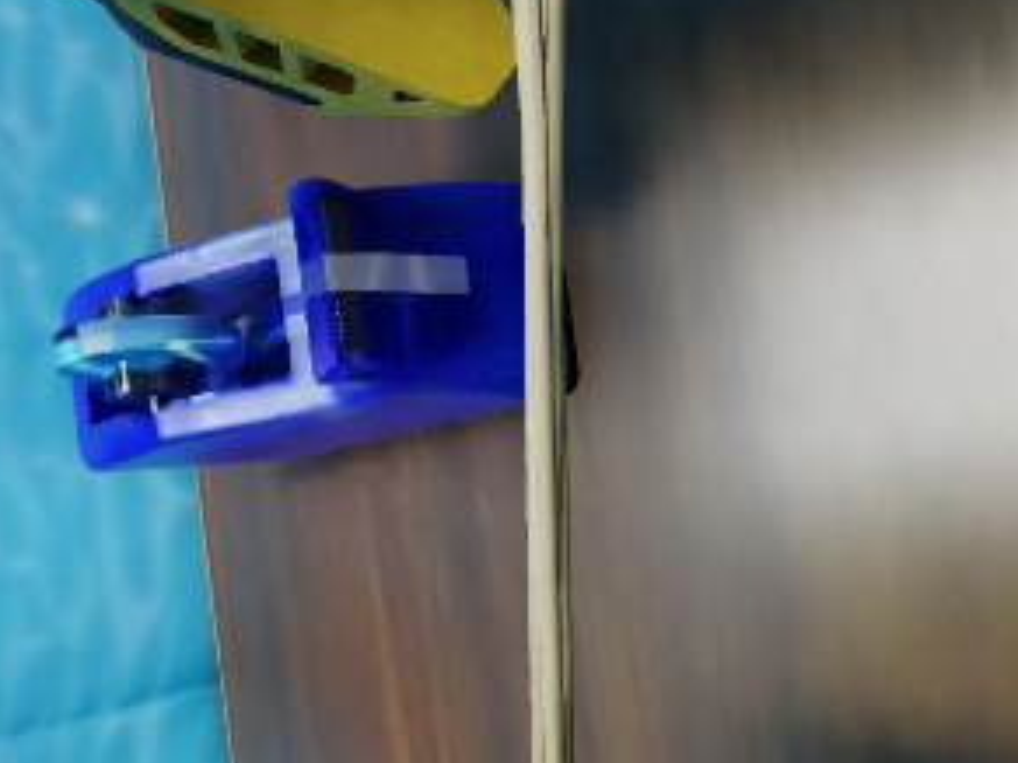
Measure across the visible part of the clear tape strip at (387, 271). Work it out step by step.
Physical size ≈ 2.9 cm
Opposite edges: (325, 269), (468, 275)
Size in the image = √((468 − 325)² + (275 − 269)²) = 143 px
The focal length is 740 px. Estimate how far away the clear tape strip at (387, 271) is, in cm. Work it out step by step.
Depth = focal length × physical size ÷ size in the image = 740 × 2.9 ÷ 143 = 15.0 cm
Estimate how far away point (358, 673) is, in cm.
26.2
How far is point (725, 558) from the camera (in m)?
0.164
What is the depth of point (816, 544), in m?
0.151
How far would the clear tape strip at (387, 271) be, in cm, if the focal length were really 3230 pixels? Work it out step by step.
Depth = focal length × physical size ÷ size in the image = 3230 × 2.9 ÷ 143 = 65.5 cm
